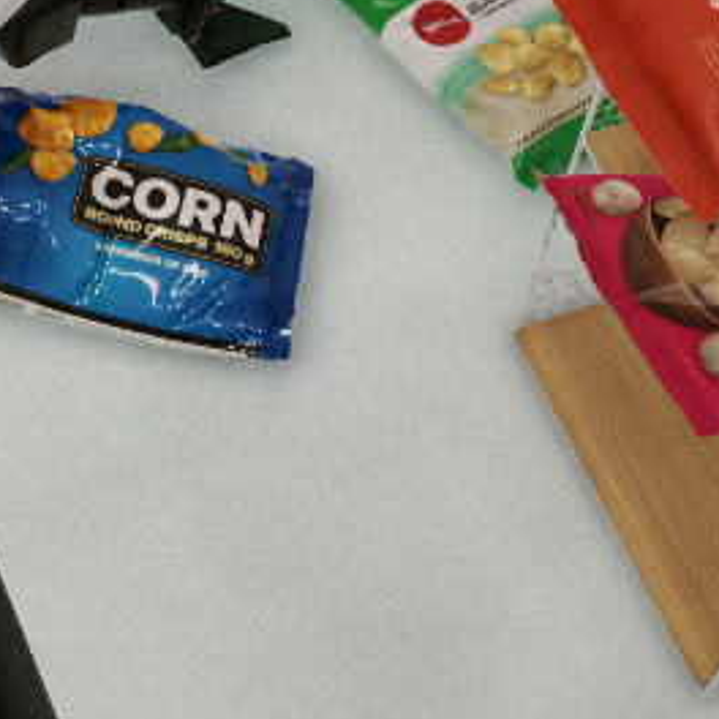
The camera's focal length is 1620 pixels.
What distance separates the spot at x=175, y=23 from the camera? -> The depth is 1242 millimetres.
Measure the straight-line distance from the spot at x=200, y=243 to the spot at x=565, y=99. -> It's about 323 millimetres.
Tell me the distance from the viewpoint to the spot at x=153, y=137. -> Roughly 1165 millimetres.
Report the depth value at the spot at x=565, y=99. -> Roughly 1270 millimetres.
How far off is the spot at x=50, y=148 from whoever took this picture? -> It's about 1150 millimetres away.
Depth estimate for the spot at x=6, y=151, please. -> About 1144 millimetres.
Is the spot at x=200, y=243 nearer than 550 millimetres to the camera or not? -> no
